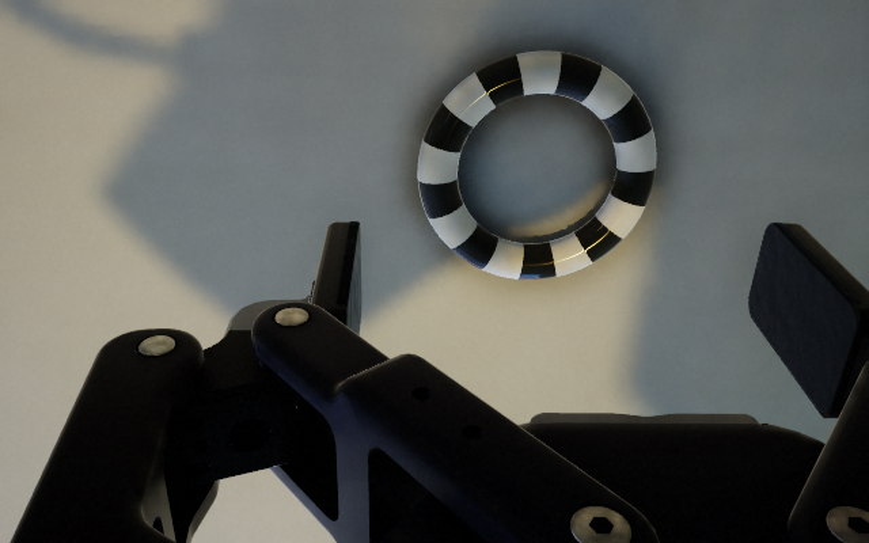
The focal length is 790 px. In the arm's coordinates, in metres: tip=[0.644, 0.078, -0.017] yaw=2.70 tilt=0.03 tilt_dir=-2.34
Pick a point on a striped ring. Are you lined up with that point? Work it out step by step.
Striped ring: pixel (600, 228)
Where the gripper would land: (527, 177)
Gap right in the picture ≈ 0.019 m
Gap up in the picture ≈ -0.011 m
Picture right, in the arm's axes = (cos(yaw), sin(yaw)) = (cos(2.70), sin(2.70)) = (-0.904, 0.427)
Picture up, in the arm's axes = (-sin(yaw), cos(yaw)) = (-0.427, -0.904)
Move = gap right × picture right + gap up × picture up = 0.019 × (-0.904, 0.427) + (-0.011) × (-0.427, -0.904) = (-0.012, 0.018) m
Target = tip + move = (0.644, 0.078) + (-0.012, 0.018) = (0.632, 0.096) m
Distance to move = √((-0.012)² + 0.018²) = 0.022 m
Lined up (within 0.02 m)? 0.022 ≥ 0.02, so no
